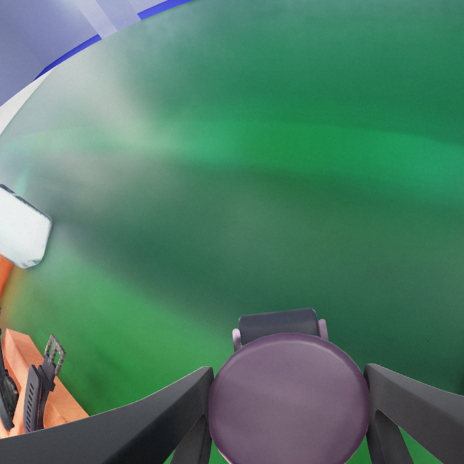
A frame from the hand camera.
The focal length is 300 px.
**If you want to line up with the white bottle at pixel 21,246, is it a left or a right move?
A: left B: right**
A: left

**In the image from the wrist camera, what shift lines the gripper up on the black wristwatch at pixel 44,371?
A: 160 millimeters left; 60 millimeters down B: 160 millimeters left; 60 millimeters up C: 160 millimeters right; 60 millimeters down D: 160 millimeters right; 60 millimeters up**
A: 160 millimeters left; 60 millimeters down

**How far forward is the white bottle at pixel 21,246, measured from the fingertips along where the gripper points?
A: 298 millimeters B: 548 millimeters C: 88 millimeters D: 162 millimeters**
D: 162 millimeters

